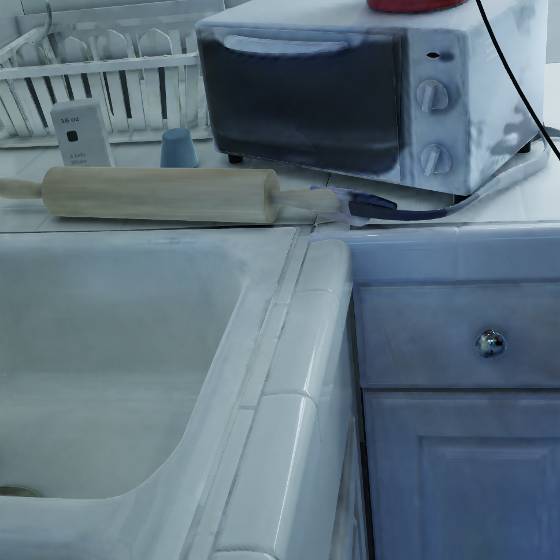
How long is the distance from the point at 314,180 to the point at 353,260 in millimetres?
186

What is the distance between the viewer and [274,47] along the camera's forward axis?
2.969 ft

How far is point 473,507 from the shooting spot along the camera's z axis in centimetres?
103.7

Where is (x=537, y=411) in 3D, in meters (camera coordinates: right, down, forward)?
(0.296, 0.151, 0.948)

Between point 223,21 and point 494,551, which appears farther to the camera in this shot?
point 494,551

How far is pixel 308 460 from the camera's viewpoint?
59.9cm

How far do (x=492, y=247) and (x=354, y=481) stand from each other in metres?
0.297

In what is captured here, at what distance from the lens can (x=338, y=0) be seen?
997 mm

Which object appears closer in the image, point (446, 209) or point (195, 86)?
point (446, 209)

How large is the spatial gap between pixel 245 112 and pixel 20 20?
63.1cm

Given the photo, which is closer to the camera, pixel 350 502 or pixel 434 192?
pixel 350 502

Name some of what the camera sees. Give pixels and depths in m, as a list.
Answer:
- rolling pin (240, 189): 0.891 m
- white carton (75, 147): 1.071 m
- blue cup (184, 149): 1.084 m

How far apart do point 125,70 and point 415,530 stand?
2.440ft

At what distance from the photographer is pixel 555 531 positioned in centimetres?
104.2

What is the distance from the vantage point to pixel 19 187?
3.278ft

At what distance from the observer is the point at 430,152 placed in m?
0.874

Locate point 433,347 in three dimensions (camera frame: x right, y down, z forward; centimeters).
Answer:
(17.3, 7.6, 93.0)

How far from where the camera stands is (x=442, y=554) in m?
1.090
